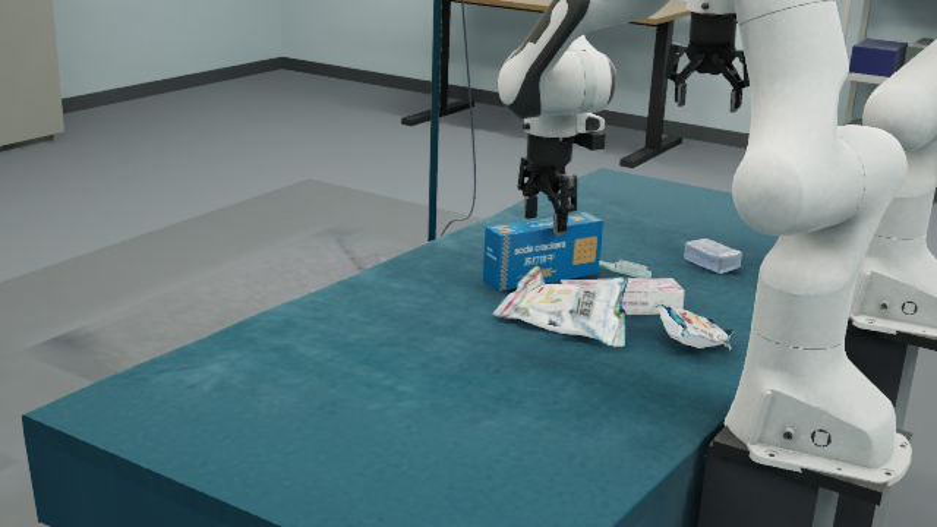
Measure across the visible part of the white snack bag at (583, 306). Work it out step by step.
Real span ~ 19.2 cm
Edges: (506, 297), (626, 312)
Span in pixels = sqrt((626 - 506)**2 + (312 - 297)**2) = 121 px
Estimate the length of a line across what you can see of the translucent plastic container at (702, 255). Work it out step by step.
Real span ~ 10.3 cm
Edges: (685, 245), (739, 266)
Span in pixels = sqrt((739 - 685)**2 + (266 - 245)**2) = 58 px
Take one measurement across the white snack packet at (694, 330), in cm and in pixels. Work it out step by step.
Real span ~ 10.3 cm
Edges: (661, 318), (728, 342)
Span in pixels = sqrt((728 - 661)**2 + (342 - 318)**2) = 71 px
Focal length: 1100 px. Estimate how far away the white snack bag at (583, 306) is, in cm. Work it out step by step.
Distance = focal length * real span / span in pixels = 1100 * 19.2 / 121 = 174.5 cm
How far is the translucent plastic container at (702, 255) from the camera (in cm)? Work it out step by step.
Distance = focal length * real span / span in pixels = 1100 * 10.3 / 58 = 195.3 cm
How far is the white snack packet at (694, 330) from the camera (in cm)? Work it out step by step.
Distance = focal length * real span / span in pixels = 1100 * 10.3 / 71 = 159.6 cm
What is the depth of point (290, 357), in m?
1.565
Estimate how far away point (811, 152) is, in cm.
119.9
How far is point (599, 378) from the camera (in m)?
1.543
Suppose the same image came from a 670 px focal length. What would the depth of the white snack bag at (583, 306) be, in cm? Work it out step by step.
Distance = focal length * real span / span in pixels = 670 * 19.2 / 121 = 106.3 cm
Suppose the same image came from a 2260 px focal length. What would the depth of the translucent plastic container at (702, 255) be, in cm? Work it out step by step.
Distance = focal length * real span / span in pixels = 2260 * 10.3 / 58 = 401.3 cm
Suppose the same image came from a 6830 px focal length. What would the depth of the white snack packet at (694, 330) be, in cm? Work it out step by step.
Distance = focal length * real span / span in pixels = 6830 * 10.3 / 71 = 990.8 cm
